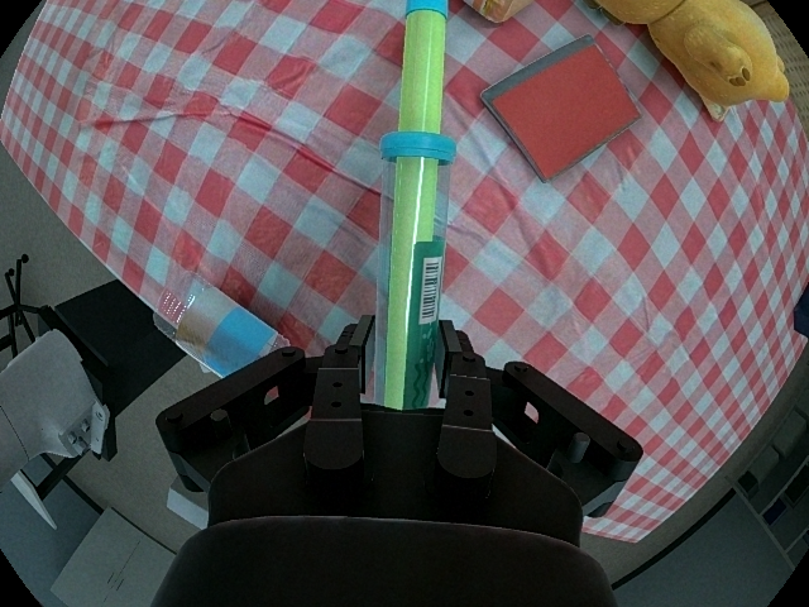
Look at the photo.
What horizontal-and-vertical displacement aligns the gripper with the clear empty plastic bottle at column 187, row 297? 166 millimeters left, 4 millimeters up
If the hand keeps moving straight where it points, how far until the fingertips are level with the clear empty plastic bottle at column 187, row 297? 54 millimeters
